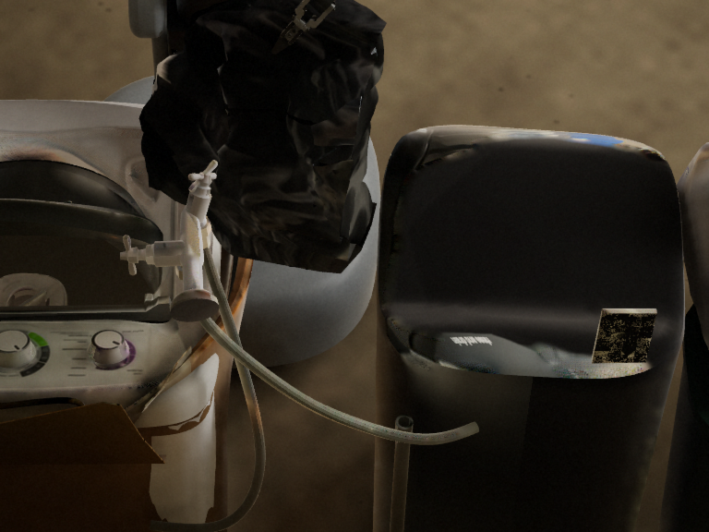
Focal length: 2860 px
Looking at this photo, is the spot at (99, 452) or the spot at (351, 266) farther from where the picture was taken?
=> spot at (351, 266)
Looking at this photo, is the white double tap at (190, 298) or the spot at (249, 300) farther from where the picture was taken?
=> spot at (249, 300)
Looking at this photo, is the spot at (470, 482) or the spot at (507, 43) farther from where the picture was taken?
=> spot at (507, 43)
